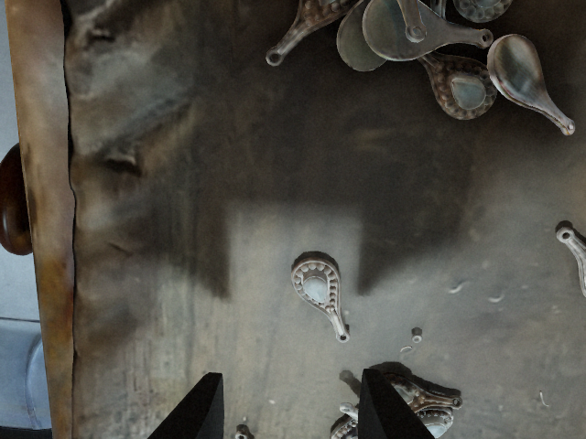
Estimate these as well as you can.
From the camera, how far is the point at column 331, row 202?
0.120 metres
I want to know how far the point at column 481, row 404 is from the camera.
0.143 metres
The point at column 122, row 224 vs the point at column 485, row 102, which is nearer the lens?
the point at column 485, row 102
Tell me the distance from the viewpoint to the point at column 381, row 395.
0.095 metres
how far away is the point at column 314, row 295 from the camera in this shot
0.124 metres
